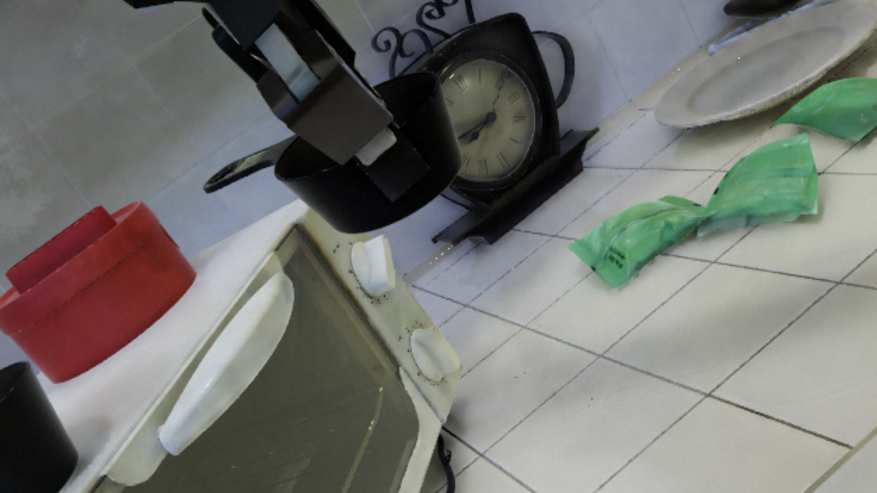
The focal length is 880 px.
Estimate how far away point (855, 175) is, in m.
0.626
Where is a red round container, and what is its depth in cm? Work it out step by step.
Position in the image: (79, 318)
Endpoints: (15, 344), (169, 234)
Size in the image = √((169 - 15)² + (344 - 234)²) = 189 px
Real size ≈ 11.7 cm
Depth = focal length × real size / size in the image = 880 × 11.7 / 189 = 54.5 cm
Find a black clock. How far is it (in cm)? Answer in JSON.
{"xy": [467, 65], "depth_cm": 86.7}
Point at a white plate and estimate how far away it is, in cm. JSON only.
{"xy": [804, 41], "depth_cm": 85.3}
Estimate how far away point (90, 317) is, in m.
0.524
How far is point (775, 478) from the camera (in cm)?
43.7
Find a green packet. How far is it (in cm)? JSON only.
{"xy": [774, 177], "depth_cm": 63.0}
